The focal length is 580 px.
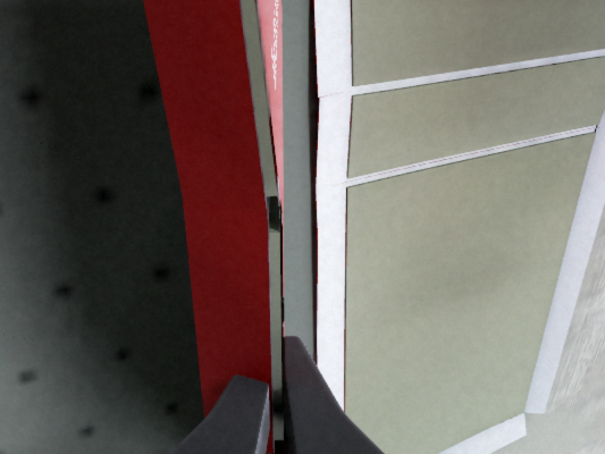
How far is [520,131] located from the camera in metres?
0.302

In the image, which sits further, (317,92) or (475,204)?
(475,204)

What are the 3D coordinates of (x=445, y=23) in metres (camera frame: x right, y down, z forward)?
(0.062, -0.089, 0.252)

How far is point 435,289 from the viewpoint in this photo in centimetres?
33.4

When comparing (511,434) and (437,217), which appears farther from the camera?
(511,434)

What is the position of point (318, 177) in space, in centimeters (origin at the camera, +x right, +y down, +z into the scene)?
(0.7, -2.2, 26.3)

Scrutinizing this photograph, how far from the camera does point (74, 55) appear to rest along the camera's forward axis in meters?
0.202

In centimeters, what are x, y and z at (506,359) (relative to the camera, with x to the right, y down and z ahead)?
(14.2, 9.2, 40.1)

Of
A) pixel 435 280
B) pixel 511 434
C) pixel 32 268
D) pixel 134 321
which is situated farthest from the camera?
pixel 511 434

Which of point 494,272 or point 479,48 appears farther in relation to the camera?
point 494,272

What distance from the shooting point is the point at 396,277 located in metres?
0.315

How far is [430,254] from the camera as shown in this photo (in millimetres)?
319

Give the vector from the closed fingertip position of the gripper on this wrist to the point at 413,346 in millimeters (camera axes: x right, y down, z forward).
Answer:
(72, 45, 231)

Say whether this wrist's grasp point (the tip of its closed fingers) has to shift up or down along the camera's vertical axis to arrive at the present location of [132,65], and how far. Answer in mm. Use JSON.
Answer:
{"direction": "up", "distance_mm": 86}

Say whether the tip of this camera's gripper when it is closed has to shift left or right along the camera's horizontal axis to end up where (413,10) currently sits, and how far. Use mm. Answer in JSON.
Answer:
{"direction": "right", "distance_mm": 52}

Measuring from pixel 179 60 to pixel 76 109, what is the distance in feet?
0.511

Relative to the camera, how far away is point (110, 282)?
247 millimetres

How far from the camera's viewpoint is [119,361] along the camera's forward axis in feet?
0.878

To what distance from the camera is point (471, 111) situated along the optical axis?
0.280 m

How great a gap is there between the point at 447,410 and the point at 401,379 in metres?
0.063

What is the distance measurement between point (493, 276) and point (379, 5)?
0.187 metres

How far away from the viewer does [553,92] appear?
0.296 meters

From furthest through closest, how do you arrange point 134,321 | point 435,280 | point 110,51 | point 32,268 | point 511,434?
point 511,434 > point 435,280 > point 134,321 > point 32,268 > point 110,51

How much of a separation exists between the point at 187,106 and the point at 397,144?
208 millimetres

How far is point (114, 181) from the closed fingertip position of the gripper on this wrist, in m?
0.138

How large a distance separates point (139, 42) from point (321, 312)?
161 mm

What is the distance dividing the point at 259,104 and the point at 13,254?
19.0 centimetres
